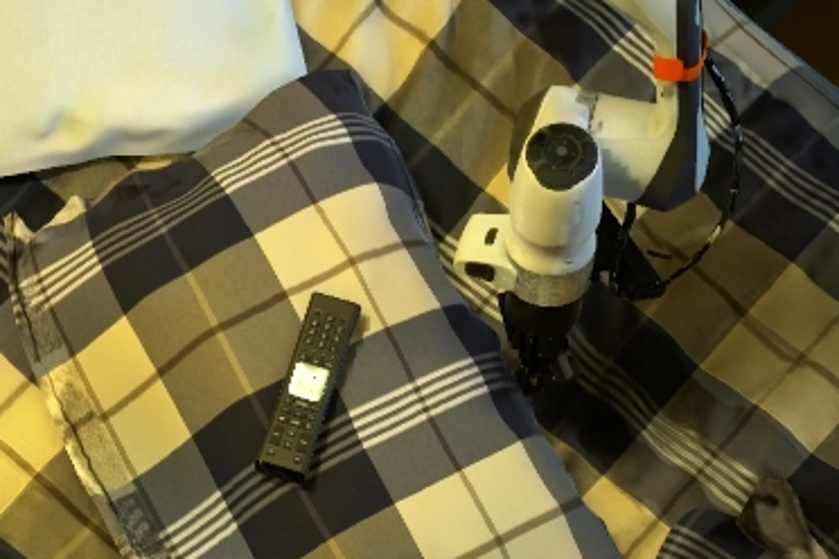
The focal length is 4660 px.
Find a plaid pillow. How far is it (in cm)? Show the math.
Location: (197, 364)
Edges: (111, 536), (496, 333)
Size in pixels = √((496 − 111)² + (536 − 333)²) = 435 px
Actual size ≈ 43.2 cm
Depth = focal length × actual size ÷ size in pixels = 4660 × 43.2 ÷ 435 = 462.8 cm
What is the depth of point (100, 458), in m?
4.595
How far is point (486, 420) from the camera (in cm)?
454.7
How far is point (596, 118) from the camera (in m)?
4.419
